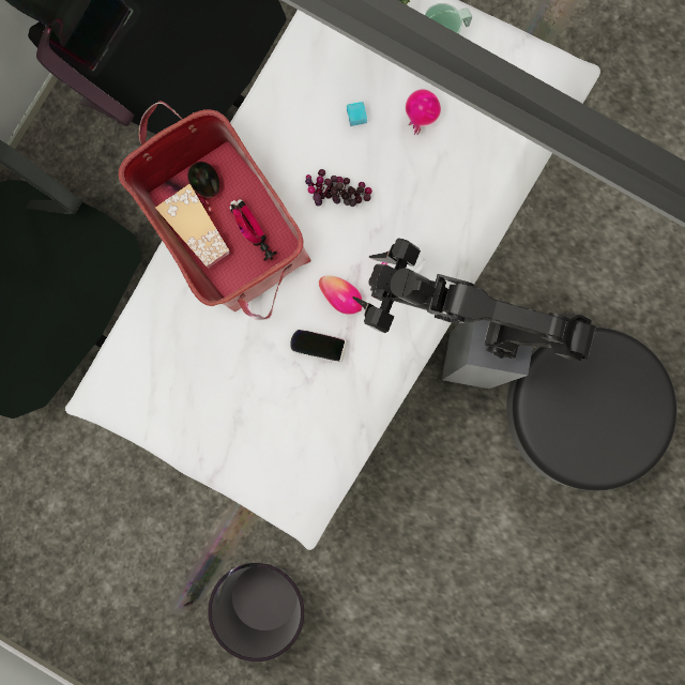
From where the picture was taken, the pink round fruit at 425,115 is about 2.44 m away.
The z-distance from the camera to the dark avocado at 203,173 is 2.43 m.
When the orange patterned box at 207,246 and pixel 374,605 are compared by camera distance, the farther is pixel 374,605.
